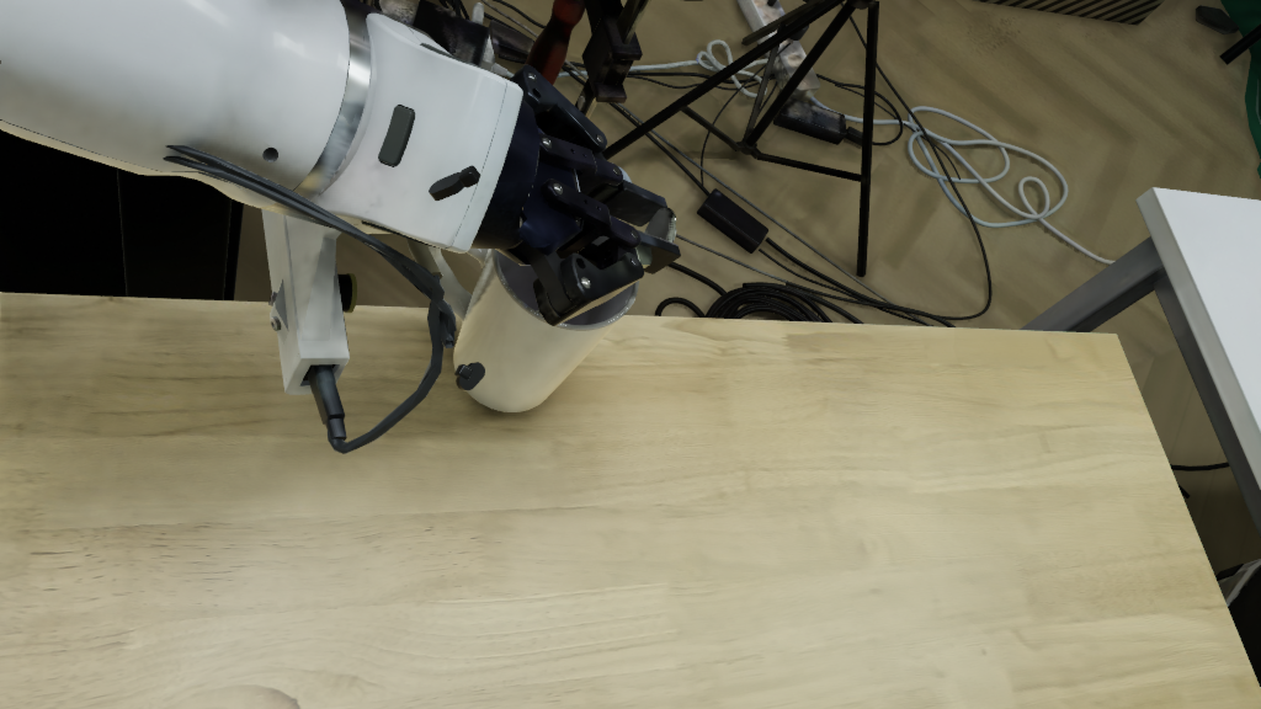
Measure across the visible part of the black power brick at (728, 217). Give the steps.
Actual size ≈ 11.4 cm
Edge pixels: (705, 200), (761, 242)
Size in the image = √((761 - 705)² + (242 - 200)²) = 70 px
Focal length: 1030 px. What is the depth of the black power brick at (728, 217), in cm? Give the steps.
Depth = focal length × actual size / size in the image = 1030 × 11.4 / 70 = 167.7 cm
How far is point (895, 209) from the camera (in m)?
1.893
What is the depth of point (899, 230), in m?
1.871
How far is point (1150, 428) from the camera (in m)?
0.868
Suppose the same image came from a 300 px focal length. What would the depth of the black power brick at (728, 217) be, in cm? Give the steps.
Depth = focal length × actual size / size in the image = 300 × 11.4 / 70 = 48.9 cm
